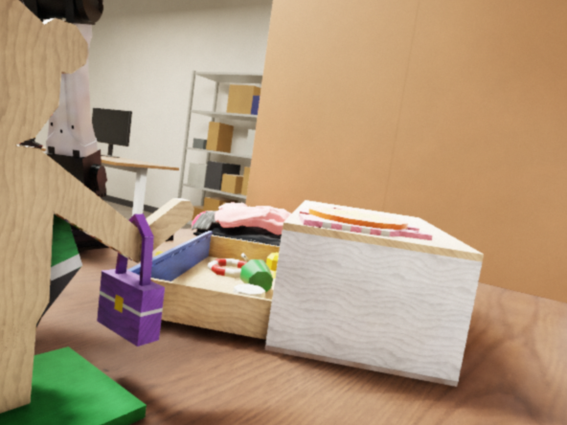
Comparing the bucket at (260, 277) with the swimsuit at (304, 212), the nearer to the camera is the swimsuit.
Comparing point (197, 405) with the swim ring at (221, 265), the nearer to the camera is point (197, 405).
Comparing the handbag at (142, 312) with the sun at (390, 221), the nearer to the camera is the handbag.
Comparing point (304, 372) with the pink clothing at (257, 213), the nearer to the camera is point (304, 372).
